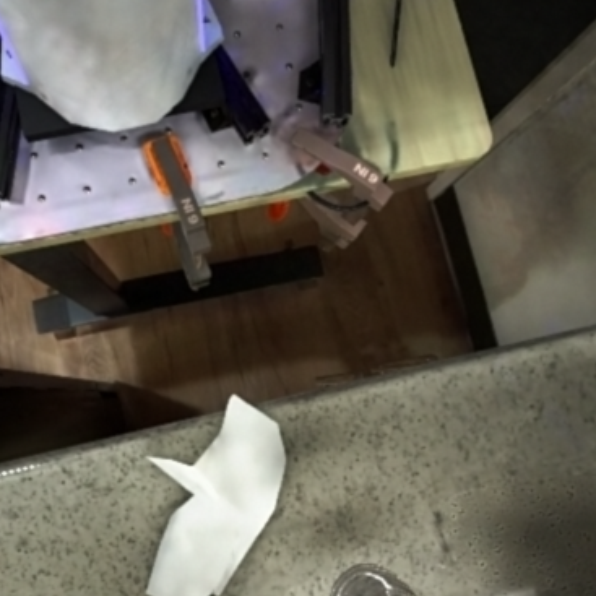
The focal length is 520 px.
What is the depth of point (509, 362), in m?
0.409
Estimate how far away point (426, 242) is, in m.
1.320
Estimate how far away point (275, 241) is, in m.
1.308
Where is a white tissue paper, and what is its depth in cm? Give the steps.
Position in the image: (207, 556)
Edge pixels: (147, 585), (258, 411)
Apparent span = √((258 - 147)² + (585 - 411)²) = 206 px
True span ≈ 14.7 cm
Depth = focal length × true span / apparent span = 520 × 14.7 / 206 = 37.1 cm
